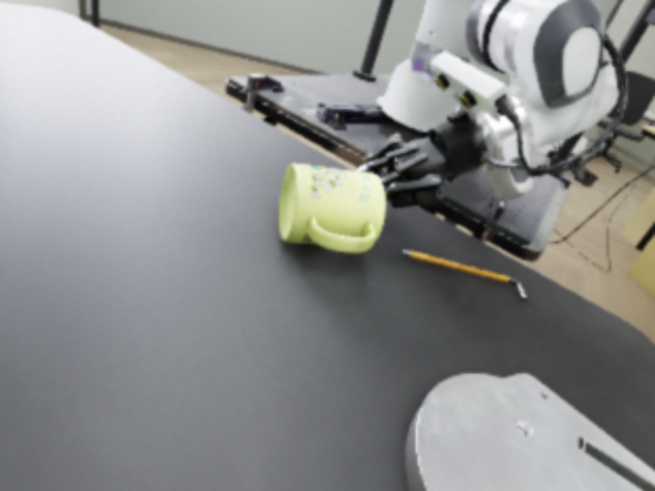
Operator: The yellow mug — how wide is it in reality? Tell me briefly.
Robot: In reality, the yellow mug is 0.120 m wide.
